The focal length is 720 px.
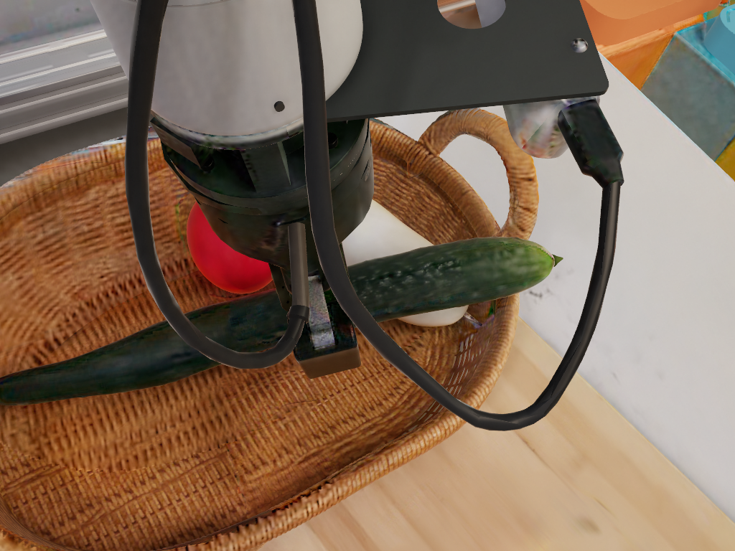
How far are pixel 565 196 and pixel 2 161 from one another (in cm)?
58.3

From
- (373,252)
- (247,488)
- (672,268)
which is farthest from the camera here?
(672,268)

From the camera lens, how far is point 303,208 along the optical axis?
0.257 m

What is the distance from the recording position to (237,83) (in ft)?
0.615

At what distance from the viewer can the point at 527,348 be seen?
520 mm

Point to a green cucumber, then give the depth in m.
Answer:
[452,270], 0.425 m

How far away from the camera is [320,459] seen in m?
0.445

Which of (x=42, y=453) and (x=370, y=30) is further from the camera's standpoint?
(x=42, y=453)

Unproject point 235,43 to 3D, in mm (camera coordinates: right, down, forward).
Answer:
(-32, -57, 175)

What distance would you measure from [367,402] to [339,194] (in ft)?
0.785

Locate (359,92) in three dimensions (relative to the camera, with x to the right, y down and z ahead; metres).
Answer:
(-0.002, -0.054, 0.212)

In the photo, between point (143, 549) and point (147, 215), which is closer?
point (147, 215)

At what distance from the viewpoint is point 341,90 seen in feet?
0.698

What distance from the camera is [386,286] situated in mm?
426

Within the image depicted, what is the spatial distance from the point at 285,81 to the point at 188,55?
2.7 cm

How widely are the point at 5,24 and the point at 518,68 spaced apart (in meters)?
0.598

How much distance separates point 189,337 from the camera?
194 millimetres

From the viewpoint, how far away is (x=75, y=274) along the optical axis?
1.564 ft
